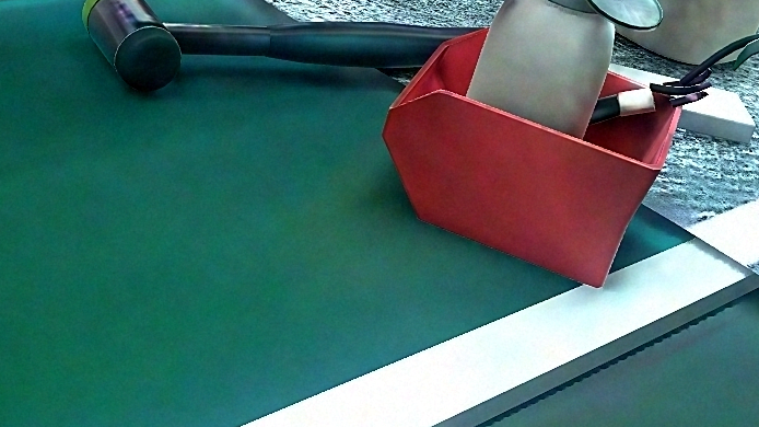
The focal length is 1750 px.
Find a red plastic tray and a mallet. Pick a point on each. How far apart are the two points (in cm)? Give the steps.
Red plastic tray: at (443, 146), depth ≈ 78.7 cm
Mallet: at (108, 13), depth ≈ 84.0 cm
Gap across the image ≈ 17.4 cm
Depth gap = 84.0 - 78.7 = 5.3 cm
Straight-line distance = √(gap across the image² + depth gap²) = √(17.4² + 5.3²) = 18.2 cm
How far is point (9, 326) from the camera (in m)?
0.64
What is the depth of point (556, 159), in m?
0.78
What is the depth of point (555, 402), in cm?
72.9
